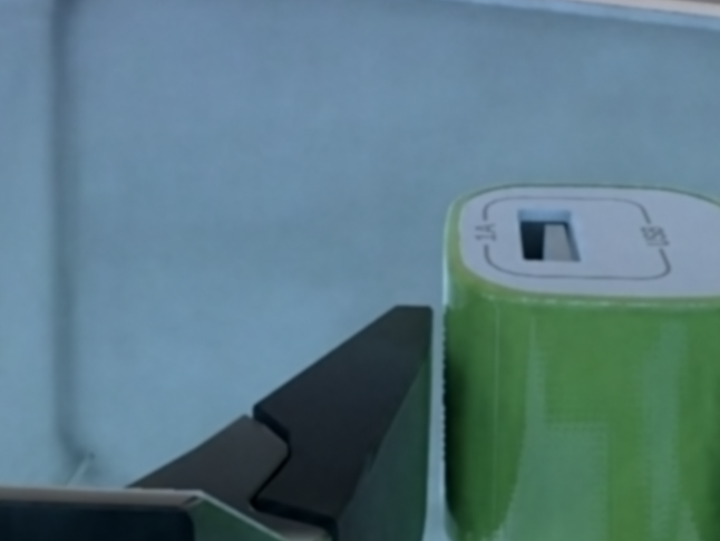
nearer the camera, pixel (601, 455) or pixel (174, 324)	pixel (601, 455)
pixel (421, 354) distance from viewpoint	3.6 inches
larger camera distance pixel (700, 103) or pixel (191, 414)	pixel (191, 414)
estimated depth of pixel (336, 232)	8.4 inches
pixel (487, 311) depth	3.4 inches
